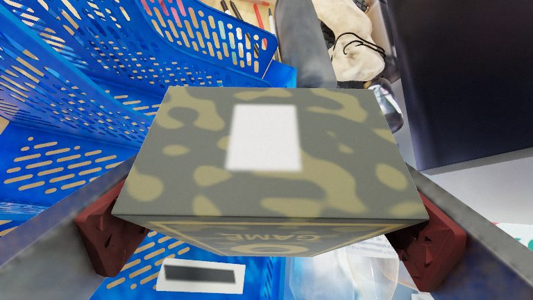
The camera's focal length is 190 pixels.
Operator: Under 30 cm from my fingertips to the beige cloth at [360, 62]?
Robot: no
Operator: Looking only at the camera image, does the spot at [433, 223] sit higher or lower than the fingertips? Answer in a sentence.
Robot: In the camera image, the spot at [433, 223] appears lower than the fingertips.
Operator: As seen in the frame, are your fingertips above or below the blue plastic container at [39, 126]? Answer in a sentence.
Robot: In the frame, the fingertips are below the blue plastic container at [39, 126].
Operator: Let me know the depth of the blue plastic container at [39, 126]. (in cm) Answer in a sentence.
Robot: Seen from the camera, the blue plastic container at [39, 126] lies at a depth of 20.4 cm.
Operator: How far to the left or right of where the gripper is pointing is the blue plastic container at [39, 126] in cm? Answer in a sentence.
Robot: Lining my fingers up with the blue plastic container at [39, 126] takes a sideways move of 25.1 cm to the left.
